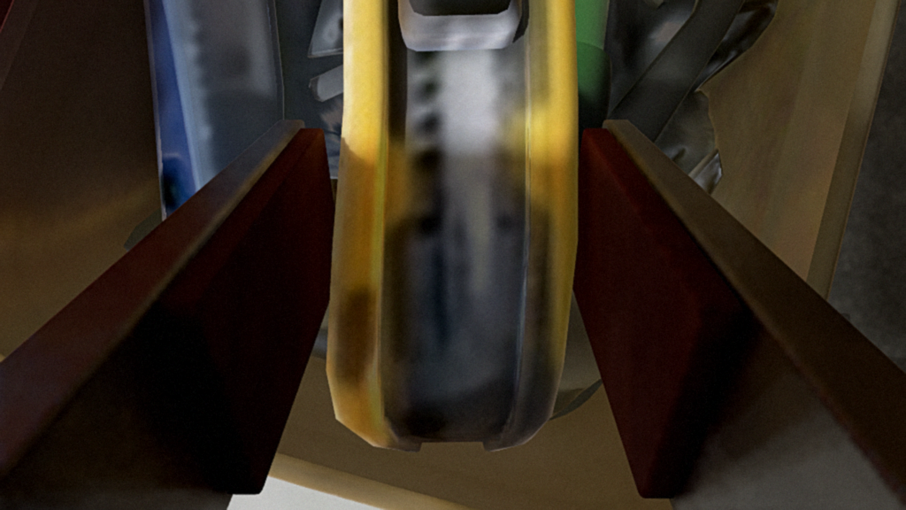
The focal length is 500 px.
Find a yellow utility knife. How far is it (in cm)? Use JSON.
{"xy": [405, 310], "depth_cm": 7.3}
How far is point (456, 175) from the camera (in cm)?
7.3
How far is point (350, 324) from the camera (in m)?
0.067
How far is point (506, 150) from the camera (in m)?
0.073
